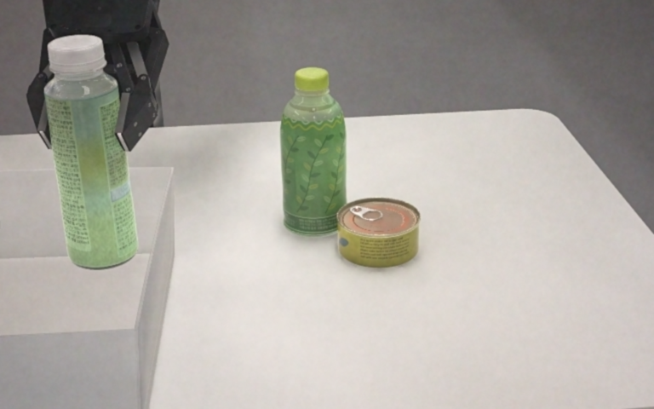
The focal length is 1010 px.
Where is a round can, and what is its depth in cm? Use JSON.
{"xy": [386, 226], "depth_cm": 89.8}
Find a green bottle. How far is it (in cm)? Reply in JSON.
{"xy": [311, 148], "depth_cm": 89.9}
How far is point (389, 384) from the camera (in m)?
0.740
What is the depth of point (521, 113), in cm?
121.4
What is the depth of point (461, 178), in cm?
105.4
